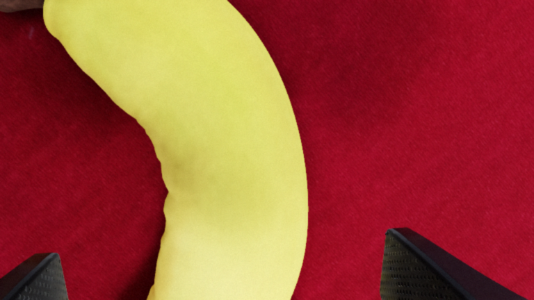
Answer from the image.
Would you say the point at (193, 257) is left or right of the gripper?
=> left
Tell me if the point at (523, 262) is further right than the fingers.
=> yes
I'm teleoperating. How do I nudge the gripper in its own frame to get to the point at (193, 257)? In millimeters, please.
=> 11 mm to the left, 11 mm down, 21 mm forward
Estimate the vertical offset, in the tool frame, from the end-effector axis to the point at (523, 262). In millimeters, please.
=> 49 mm down
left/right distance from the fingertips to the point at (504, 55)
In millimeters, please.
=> 116 mm to the right
